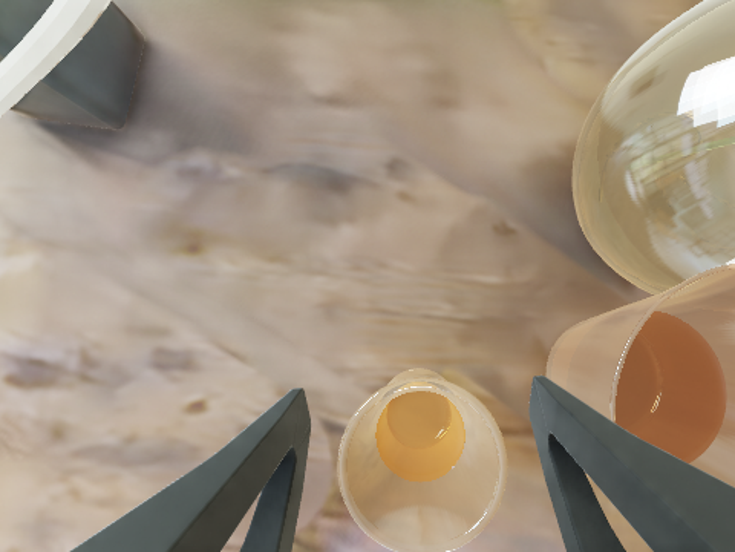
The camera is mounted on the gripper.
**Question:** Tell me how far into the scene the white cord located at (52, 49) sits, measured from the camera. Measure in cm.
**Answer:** Depth: 7.2 centimetres.

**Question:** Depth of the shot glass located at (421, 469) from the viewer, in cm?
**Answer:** Maybe 12.7 centimetres.

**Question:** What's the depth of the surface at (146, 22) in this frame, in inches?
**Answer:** That's 8.2 inches.

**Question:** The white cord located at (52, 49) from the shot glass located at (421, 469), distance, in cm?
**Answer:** Roughly 13.5 centimetres in a straight line.

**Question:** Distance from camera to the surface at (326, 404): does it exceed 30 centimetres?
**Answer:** No

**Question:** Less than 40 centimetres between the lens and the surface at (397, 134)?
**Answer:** Yes

